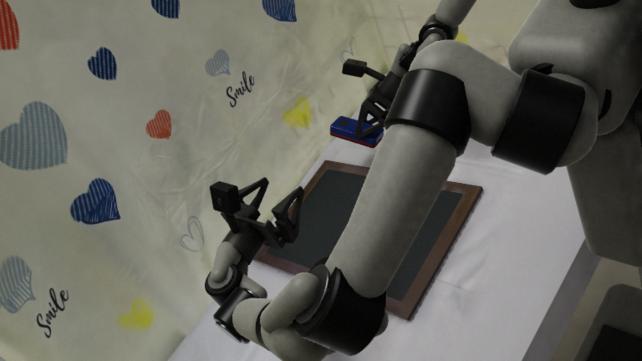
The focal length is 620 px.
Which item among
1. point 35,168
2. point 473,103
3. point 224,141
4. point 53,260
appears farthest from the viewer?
point 224,141

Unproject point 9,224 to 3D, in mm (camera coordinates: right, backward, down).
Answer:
(-518, -1028, 73)

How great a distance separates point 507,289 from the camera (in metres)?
1.026

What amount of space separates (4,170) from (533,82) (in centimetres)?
83.0

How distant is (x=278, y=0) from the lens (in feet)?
4.398

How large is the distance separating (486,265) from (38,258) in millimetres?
785

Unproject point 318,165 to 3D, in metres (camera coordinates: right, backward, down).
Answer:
(-0.007, -1.449, -0.036)

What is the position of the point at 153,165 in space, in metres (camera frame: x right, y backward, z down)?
(-0.339, -1.250, -0.031)

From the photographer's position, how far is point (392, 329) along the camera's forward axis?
107.1cm

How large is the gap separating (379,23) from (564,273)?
777 millimetres

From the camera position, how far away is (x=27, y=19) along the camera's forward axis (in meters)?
1.013

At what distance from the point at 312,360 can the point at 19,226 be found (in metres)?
0.639

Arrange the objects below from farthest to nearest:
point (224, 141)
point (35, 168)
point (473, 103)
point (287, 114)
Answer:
point (287, 114) > point (224, 141) > point (35, 168) > point (473, 103)

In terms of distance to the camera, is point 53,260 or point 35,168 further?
point 53,260

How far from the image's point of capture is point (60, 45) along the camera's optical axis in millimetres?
1062

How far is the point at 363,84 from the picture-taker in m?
1.566

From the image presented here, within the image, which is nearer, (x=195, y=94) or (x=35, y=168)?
(x=35, y=168)

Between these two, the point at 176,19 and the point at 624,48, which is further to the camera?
the point at 176,19

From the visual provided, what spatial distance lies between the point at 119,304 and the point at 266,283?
291mm

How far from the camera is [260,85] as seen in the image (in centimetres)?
138.5

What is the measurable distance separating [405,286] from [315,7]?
0.676 meters

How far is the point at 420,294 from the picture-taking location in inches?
42.49

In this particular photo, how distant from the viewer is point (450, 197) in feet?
3.915
